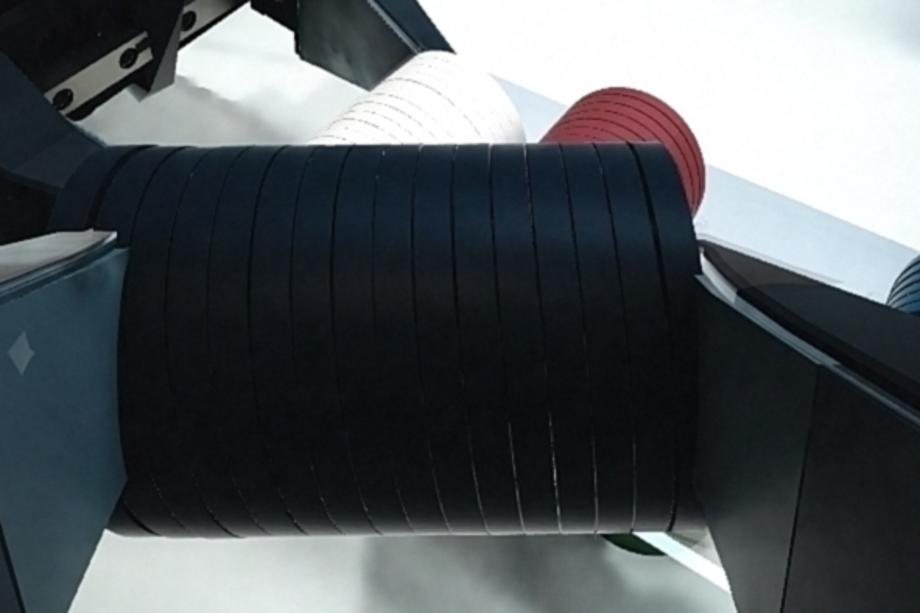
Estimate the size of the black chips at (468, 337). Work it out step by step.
Real span ≈ 4.6 cm
Edge pixels: (116, 342), (698, 335)
Span in the image = √((698 - 116)² + (342 - 335)²) = 582 px
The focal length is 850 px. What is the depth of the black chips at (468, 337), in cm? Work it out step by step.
Depth = focal length × real span / span in the image = 850 × 4.6 / 582 = 6.7 cm
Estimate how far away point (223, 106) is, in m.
0.319
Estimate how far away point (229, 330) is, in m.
0.067
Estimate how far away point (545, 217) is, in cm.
7.1
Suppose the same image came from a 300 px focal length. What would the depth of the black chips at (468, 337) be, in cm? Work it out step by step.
Depth = focal length × real span / span in the image = 300 × 4.6 / 582 = 2.4 cm
